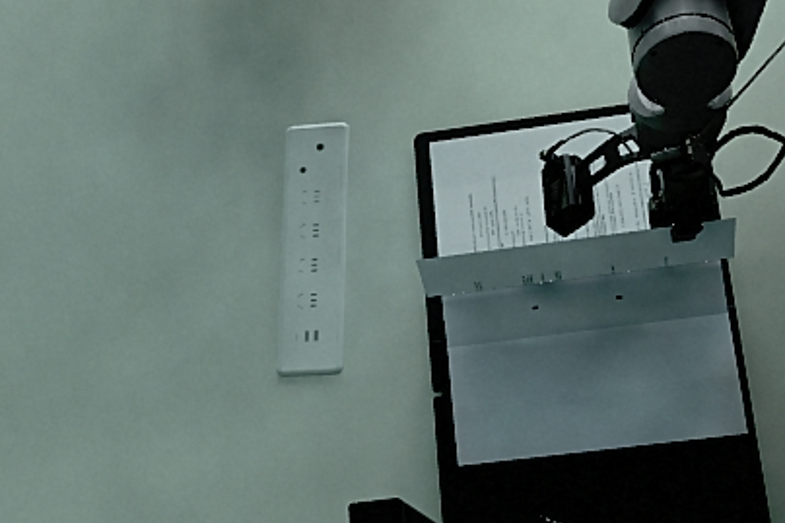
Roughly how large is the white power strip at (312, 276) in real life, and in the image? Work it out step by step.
Actual span: about 29.8 cm
Endpoints: (309, 374), (318, 124)
Span in the image = sqrt((318 - 309)^2 + (374 - 124)^2) = 250 px
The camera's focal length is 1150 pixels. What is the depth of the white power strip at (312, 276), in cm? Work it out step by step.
Depth = focal length * actual span / span in the image = 1150 * 29.8 / 250 = 137.1 cm
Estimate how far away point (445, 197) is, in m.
1.28
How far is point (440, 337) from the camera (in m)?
1.24
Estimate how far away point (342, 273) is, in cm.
128.1
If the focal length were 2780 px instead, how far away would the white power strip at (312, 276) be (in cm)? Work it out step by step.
Depth = focal length * actual span / span in the image = 2780 * 29.8 / 250 = 331.4 cm
